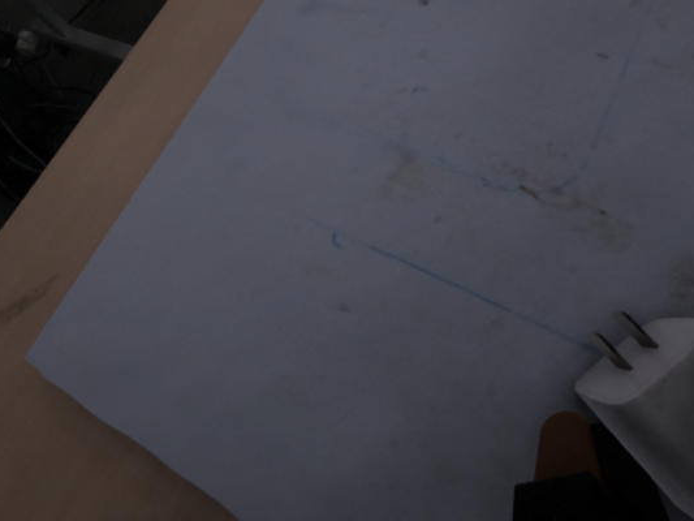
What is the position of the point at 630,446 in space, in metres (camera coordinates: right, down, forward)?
(0.102, 0.065, 0.088)

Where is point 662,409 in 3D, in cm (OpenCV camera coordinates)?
(10.0, 4.7, 7.7)

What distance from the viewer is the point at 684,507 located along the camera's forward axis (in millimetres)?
82

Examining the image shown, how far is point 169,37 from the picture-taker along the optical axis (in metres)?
0.206

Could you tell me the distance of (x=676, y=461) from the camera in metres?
0.075

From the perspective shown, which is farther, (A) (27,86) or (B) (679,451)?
(A) (27,86)

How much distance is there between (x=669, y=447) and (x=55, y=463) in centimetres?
26.3

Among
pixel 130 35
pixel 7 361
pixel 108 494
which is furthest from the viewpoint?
pixel 130 35

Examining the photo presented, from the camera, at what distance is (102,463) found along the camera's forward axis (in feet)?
0.499

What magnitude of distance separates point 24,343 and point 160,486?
4.52 inches

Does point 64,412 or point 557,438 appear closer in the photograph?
point 557,438

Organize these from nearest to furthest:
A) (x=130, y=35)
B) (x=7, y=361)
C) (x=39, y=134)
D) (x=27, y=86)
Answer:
(x=7, y=361), (x=27, y=86), (x=39, y=134), (x=130, y=35)

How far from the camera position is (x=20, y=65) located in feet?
3.966

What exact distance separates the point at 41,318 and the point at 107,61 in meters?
1.443

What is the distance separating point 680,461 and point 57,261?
0.298 metres

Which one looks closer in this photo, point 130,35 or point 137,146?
point 137,146

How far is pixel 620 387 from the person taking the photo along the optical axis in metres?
0.086

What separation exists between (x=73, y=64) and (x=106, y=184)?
4.920 ft

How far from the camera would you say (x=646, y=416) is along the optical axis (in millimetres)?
78

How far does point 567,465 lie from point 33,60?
1.898 m

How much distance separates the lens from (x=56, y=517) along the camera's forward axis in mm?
151

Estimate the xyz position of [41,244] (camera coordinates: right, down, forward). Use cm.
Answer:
(-18.2, -1.0, 18.7)

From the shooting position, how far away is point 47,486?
15.5cm
